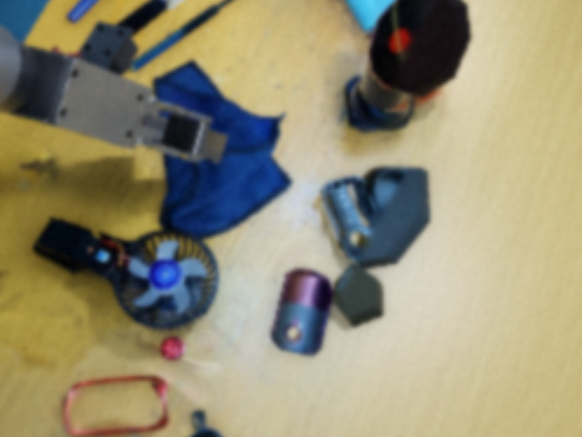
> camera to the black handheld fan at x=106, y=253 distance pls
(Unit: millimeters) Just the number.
881
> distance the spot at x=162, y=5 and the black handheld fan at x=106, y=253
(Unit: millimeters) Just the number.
223
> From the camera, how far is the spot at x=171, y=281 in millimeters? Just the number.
857
